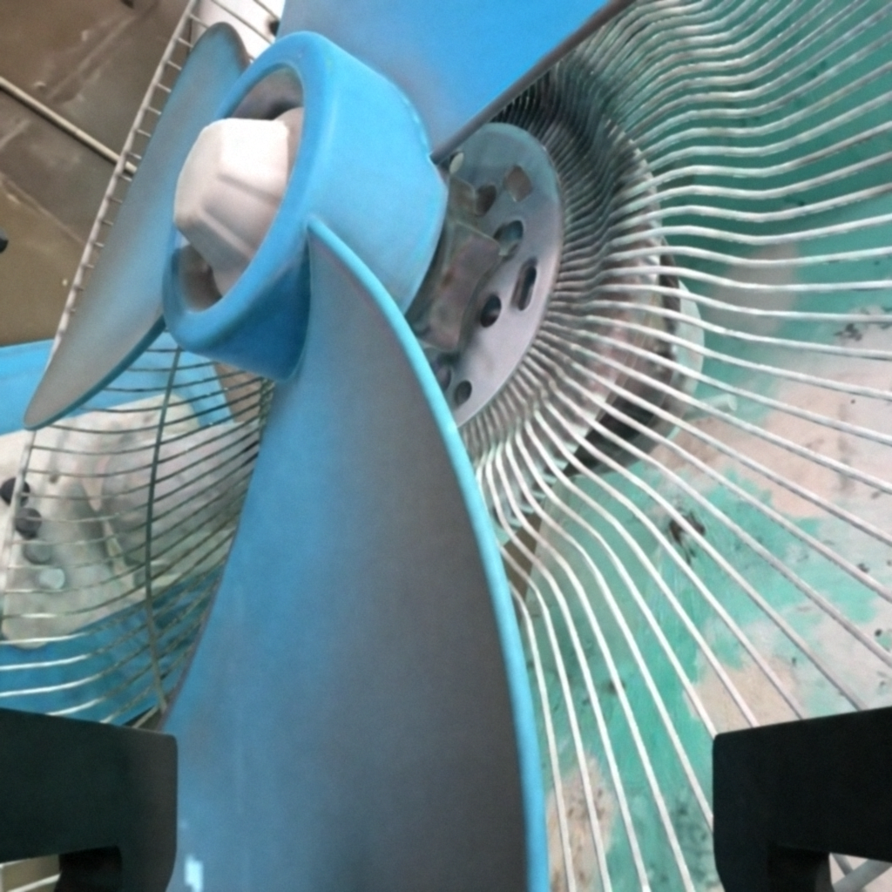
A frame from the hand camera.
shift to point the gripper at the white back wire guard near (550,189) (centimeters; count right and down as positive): 3, -11
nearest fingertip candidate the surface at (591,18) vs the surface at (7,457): surface at (591,18)
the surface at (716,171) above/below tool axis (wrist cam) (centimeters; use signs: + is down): -10
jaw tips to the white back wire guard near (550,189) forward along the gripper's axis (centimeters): 10
